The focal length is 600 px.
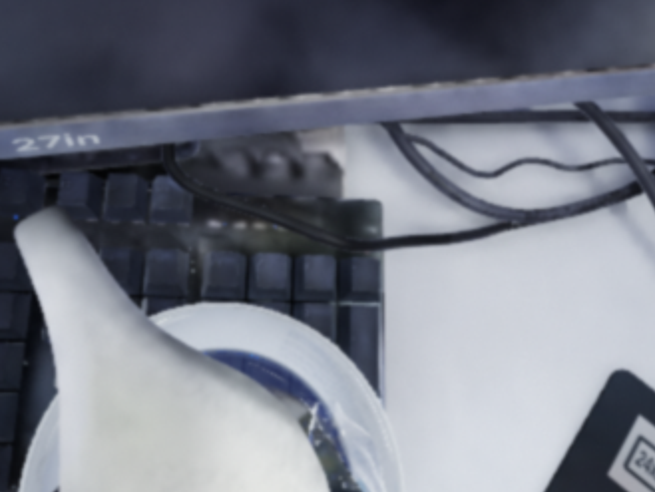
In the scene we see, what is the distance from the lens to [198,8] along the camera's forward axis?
0.123m

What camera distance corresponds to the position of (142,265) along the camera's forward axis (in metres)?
0.248

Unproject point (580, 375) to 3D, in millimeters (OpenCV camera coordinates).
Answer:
(124, 63, 310)

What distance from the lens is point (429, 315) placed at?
0.307 meters

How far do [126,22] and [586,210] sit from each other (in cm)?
27.3

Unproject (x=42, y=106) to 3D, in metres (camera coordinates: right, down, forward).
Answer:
(-0.070, -0.034, 0.142)

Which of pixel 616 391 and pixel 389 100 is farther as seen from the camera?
pixel 616 391

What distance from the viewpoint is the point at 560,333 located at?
316mm

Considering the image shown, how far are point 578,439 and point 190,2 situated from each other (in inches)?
10.53

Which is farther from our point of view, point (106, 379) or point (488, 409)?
point (488, 409)

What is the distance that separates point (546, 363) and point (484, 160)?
11.3 centimetres

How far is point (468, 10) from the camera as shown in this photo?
14.3 cm

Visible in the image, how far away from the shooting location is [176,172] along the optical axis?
0.780 feet

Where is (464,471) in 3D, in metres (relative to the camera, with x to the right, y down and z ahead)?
(0.062, 0.101, 0.285)

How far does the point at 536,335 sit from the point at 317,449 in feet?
0.787

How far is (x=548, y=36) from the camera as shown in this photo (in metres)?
0.161

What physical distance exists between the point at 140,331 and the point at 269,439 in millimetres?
15

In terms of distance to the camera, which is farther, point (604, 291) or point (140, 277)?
point (604, 291)

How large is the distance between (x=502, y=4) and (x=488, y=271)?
0.195m

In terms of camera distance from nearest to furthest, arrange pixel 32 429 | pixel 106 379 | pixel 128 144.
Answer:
1. pixel 106 379
2. pixel 128 144
3. pixel 32 429

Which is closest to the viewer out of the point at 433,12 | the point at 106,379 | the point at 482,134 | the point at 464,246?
the point at 106,379

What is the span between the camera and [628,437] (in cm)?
30.1

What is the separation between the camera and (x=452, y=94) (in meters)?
0.176
